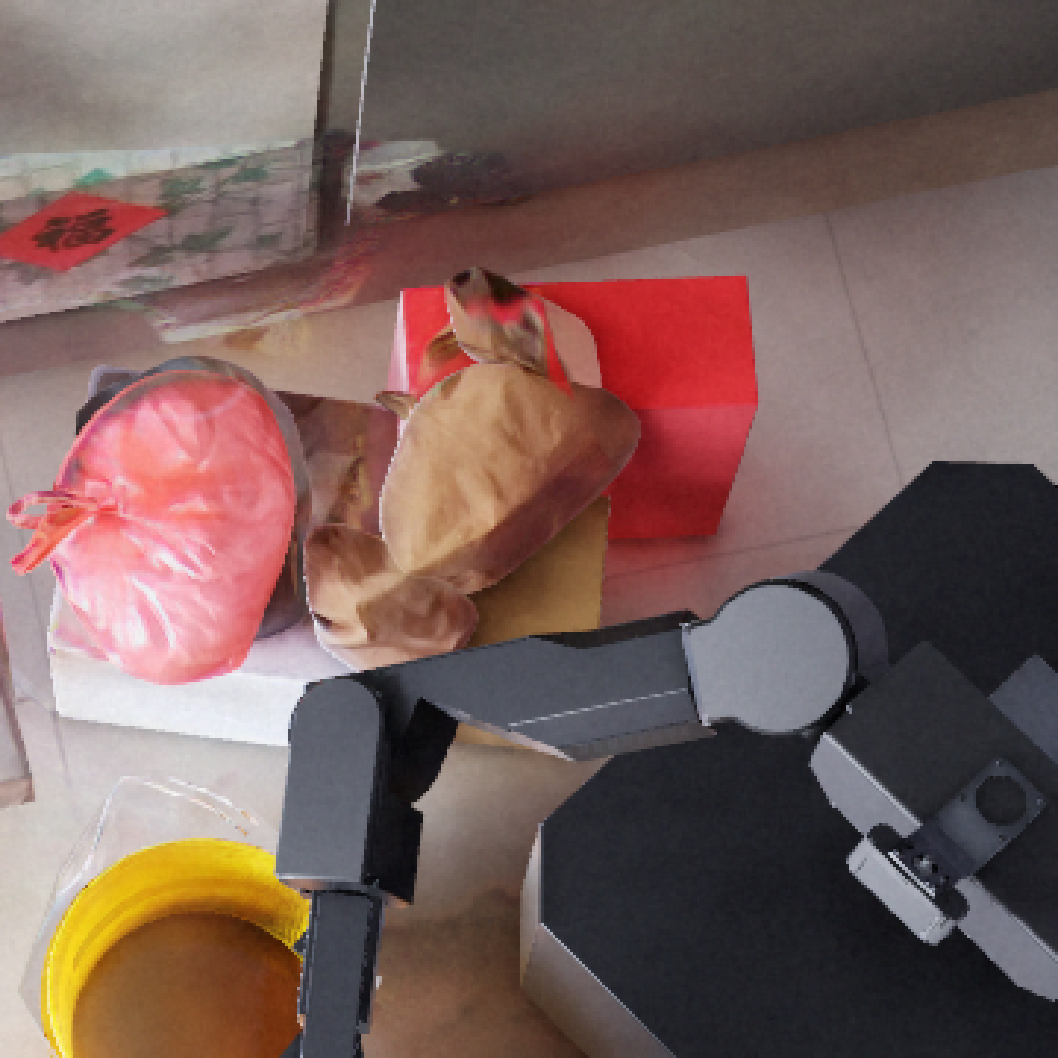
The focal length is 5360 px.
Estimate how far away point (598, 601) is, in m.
4.654
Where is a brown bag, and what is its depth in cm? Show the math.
Location: (506, 439)
Edges: (317, 631), (546, 380)
Span in the image = √((546 - 317)² + (631 - 380)²) = 340 px
Real span ≈ 29.1 cm
Distance = focal length · real span / span in the image = 5360 · 29.1 / 340 = 458.8 cm
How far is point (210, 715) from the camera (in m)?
4.751
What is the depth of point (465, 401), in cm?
453.6
